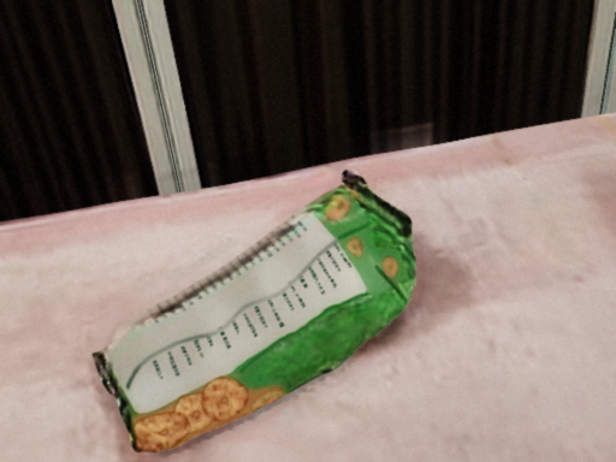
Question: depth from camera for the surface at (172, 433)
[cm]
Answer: 38.2 centimeters.

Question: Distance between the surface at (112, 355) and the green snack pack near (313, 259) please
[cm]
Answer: 13.2 centimeters.

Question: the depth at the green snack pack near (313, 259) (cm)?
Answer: 46.2 centimeters.

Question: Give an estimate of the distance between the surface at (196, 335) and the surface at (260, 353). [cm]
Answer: 3.9 centimeters.

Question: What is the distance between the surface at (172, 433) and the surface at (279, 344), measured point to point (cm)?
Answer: 7.5 centimeters.

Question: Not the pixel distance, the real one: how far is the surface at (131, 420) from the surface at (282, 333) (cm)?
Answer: 9.2 centimeters.

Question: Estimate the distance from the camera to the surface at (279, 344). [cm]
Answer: 41.6 centimeters.

